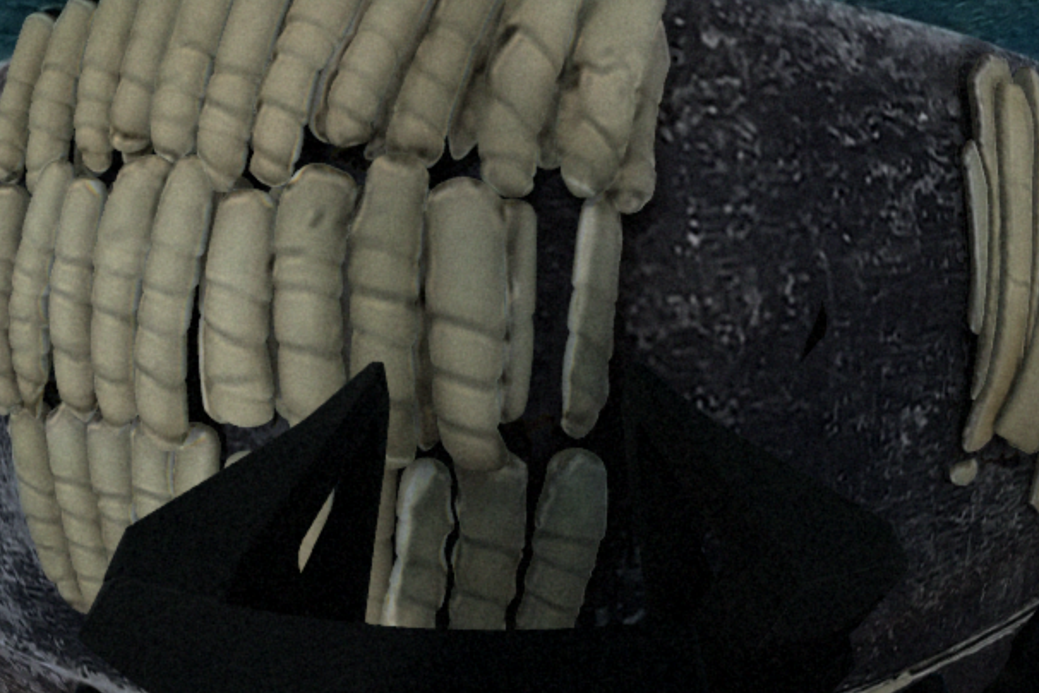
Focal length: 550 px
Tip to tip, the dough roll seen at (465, 249) measures about eighty-eight millimetres.
The breadth of the dough roll seen at (465, 249) is about twenty-three millimetres.
